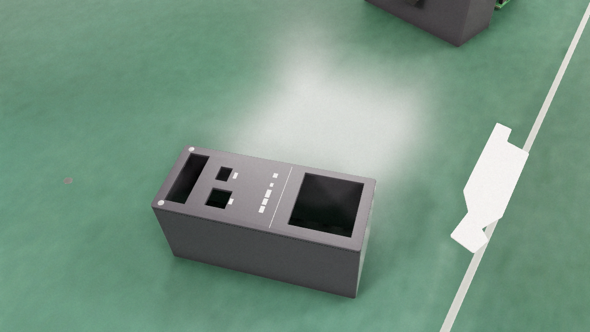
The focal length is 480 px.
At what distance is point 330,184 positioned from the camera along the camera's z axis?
9.14 inches

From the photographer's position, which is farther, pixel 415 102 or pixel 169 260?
pixel 415 102

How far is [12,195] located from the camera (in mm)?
283

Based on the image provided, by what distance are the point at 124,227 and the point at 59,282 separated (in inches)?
1.61

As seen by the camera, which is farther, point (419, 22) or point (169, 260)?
point (419, 22)

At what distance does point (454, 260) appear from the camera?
24.1cm

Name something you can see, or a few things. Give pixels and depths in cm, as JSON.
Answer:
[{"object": "dark grey enclosure", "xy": [255, 217], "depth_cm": 21.1}]

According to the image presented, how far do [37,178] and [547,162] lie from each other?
30.2cm

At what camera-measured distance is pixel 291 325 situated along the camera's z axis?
0.223 m

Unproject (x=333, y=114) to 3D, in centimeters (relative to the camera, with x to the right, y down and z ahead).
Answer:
(2.5, -3.3, 31.5)

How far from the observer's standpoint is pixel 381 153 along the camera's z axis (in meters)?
0.291

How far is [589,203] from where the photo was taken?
26.0 cm

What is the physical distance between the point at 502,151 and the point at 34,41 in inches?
14.09

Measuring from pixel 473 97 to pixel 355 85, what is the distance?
0.078m

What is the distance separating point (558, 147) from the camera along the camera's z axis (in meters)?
0.287

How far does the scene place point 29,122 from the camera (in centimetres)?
32.4

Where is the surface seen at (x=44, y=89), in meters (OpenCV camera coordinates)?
(-0.180, -0.055, 0.347)

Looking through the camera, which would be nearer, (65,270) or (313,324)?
(313,324)
